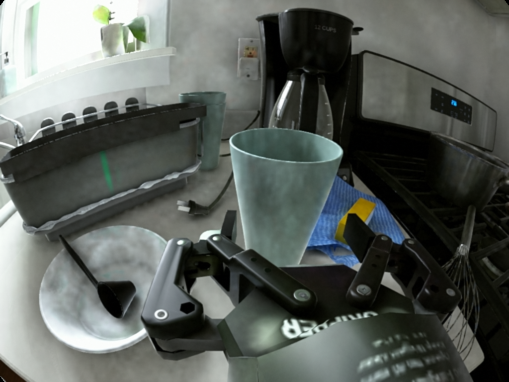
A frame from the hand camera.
### Figure out the distance from the fingertips to the larger pot at <455, 164>. No need to be exact.
13 in

### Fingertips to the silver whisk: how far? No need to be exact.
10 in

### From the wrist cam's point of view, where is the grate at <377, 158> relative to the gripper's aim, horizontally and vertically? No need to be exact.
Right by 10 in and up by 0 in

### How far across, left or right, is the surface at <355, 97> from the jaws? No need to be exact.
Right by 8 in

### Please report the left/right offset of the surface at <207, 182> from the gripper. No need to be exact.
Left by 4 in

### How much should the claw move across and up or down to aim at the surface at <266, 16>? No need to be exact.
Left by 0 in and up by 11 in

